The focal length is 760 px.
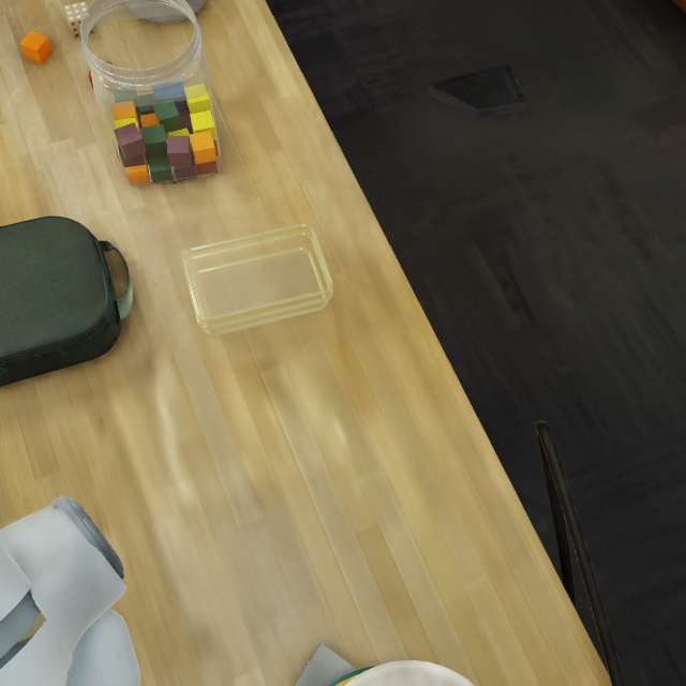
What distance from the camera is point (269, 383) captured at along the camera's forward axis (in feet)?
2.743

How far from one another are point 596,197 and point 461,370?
0.590 meters

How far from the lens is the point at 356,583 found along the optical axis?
2.491 ft

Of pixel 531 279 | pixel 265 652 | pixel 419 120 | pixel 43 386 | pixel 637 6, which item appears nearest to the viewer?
pixel 265 652

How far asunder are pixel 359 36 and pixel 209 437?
152.6cm

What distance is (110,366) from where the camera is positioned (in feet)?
2.728

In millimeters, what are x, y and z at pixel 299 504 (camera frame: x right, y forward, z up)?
(-45, 786, -168)

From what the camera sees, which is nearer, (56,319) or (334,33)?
(56,319)

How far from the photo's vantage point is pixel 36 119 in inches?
37.48

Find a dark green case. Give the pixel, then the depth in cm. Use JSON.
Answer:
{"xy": [48, 280], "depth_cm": 79.1}

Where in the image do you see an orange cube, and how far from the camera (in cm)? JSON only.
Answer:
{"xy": [40, 50], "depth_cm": 96.9}

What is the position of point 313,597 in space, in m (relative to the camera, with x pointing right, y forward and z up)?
(-0.029, 0.752, -0.253)

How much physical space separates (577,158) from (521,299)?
441mm

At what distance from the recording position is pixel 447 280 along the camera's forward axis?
1.744 m

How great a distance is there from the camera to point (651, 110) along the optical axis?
1981mm

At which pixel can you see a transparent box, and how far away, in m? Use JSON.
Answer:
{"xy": [263, 316], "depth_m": 0.828}

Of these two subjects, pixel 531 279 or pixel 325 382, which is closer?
pixel 325 382

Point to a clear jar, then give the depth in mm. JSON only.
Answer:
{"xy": [151, 133], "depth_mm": 835}

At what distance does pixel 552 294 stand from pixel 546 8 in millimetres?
893

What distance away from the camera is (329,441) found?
0.815 meters

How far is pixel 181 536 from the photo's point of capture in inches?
30.16
